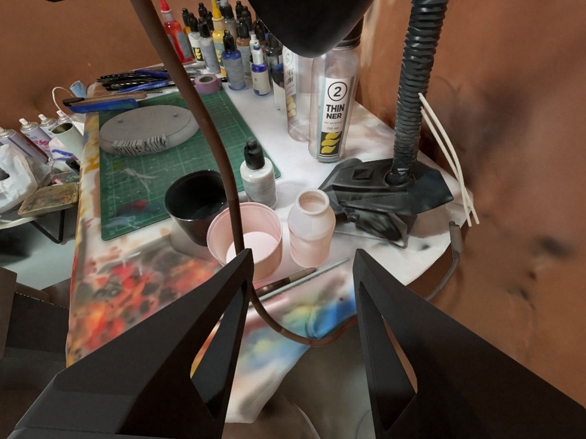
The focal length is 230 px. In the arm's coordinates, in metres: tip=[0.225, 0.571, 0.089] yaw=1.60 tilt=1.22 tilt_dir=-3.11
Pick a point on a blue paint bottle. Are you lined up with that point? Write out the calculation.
Blue paint bottle: pixel (230, 68)
Where the gripper would land if lowered straight down: (302, 315)
Offset right in the picture ~ -0.136 m
Offset up in the picture ~ 0.398 m
Picture right, in the arm's axes = (cos(yaw), sin(yaw)) = (cos(1.60), sin(1.60)) = (-0.029, 1.000)
Picture up, in the arm's axes = (-sin(yaw), cos(yaw)) = (-1.000, -0.029)
Move = offset right * picture right + offset up * picture up = -0.136 * (-0.029, 1.000) + 0.398 * (-1.000, -0.029) = (-0.394, -0.148) m
Target = tip + move = (0.225, 0.571) + (-0.394, -0.148) = (-0.169, 0.423) m
Distance to move = sqrt((-0.394)**2 + (-0.148)**2) = 0.421 m
Lined up (within 0.02 m)? 0.421 >= 0.02, so no
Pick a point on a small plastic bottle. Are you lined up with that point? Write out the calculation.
Small plastic bottle: pixel (319, 222)
Where the gripper would land if lowered straight down: (302, 315)
Offset right in the picture ~ 0.012 m
Offset up in the picture ~ 0.051 m
Picture right, in the arm's axes = (cos(yaw), sin(yaw)) = (cos(1.60), sin(1.60)) = (-0.029, 1.000)
Picture up, in the arm's axes = (-sin(yaw), cos(yaw)) = (-1.000, -0.029)
Move = offset right * picture right + offset up * picture up = 0.012 * (-0.029, 1.000) + 0.051 * (-1.000, -0.029) = (-0.051, 0.011) m
Target = tip + move = (0.225, 0.571) + (-0.051, 0.011) = (0.174, 0.582) m
Distance to move = sqrt((-0.051)**2 + 0.011**2) = 0.052 m
Lined up (within 0.02 m)? 0.052 >= 0.02, so no
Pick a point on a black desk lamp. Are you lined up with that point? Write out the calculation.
Black desk lamp: pixel (391, 187)
Where the gripper would land if lowered straight down: (302, 315)
Offset right in the picture ~ 0.076 m
Offset up in the picture ~ 0.094 m
Picture right, in the arm's axes = (cos(yaw), sin(yaw)) = (cos(1.60), sin(1.60)) = (-0.029, 1.000)
Picture up, in the arm's axes = (-sin(yaw), cos(yaw)) = (-1.000, -0.029)
Move = offset right * picture right + offset up * picture up = 0.076 * (-0.029, 1.000) + 0.094 * (-1.000, -0.029) = (-0.096, 0.073) m
Target = tip + move = (0.225, 0.571) + (-0.096, 0.073) = (0.129, 0.644) m
Distance to move = sqrt((-0.096)**2 + 0.073**2) = 0.121 m
Lined up (within 0.02 m)? 0.121 >= 0.02, so no
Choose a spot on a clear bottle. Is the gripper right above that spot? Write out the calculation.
Clear bottle: pixel (333, 91)
Where the gripper would land if lowered straight down: (302, 315)
Offset right in the picture ~ 0.028 m
Offset up in the picture ~ 0.198 m
Picture right, in the arm's axes = (cos(yaw), sin(yaw)) = (cos(1.60), sin(1.60)) = (-0.029, 1.000)
Picture up, in the arm's axes = (-sin(yaw), cos(yaw)) = (-1.000, -0.029)
Move = offset right * picture right + offset up * picture up = 0.028 * (-0.029, 1.000) + 0.198 * (-1.000, -0.029) = (-0.199, 0.022) m
Target = tip + move = (0.225, 0.571) + (-0.199, 0.022) = (0.026, 0.593) m
Distance to move = sqrt((-0.199)**2 + 0.022**2) = 0.200 m
Lined up (within 0.02 m)? 0.200 >= 0.02, so no
